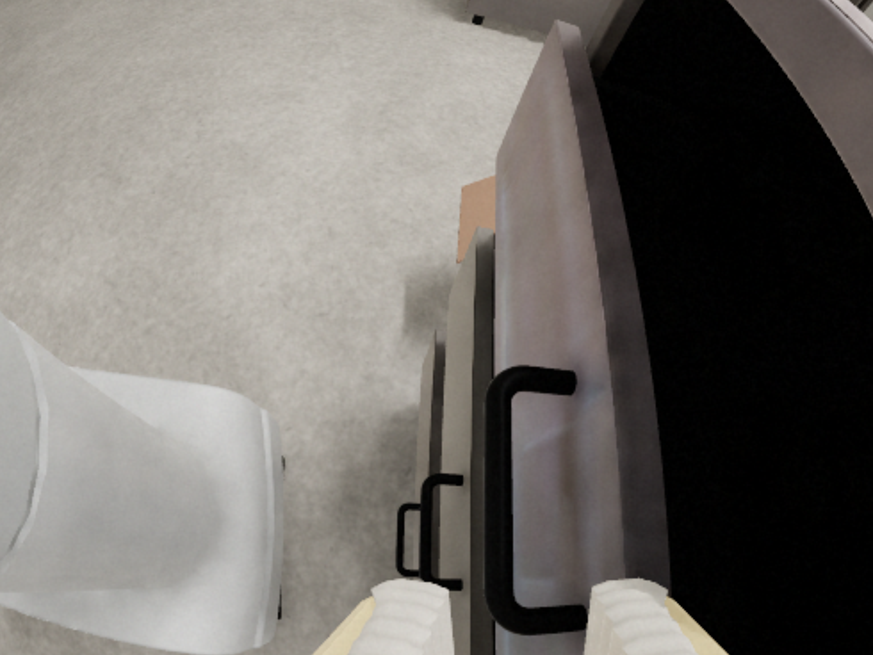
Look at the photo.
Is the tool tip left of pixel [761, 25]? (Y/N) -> Y
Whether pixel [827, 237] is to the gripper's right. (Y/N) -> Y
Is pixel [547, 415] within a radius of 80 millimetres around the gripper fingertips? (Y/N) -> N
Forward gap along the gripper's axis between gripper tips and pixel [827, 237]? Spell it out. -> three hundred five millimetres
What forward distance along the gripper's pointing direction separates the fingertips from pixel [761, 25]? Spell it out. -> eighteen millimetres
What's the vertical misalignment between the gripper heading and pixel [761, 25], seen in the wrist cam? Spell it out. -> up: one hundred forty-three millimetres
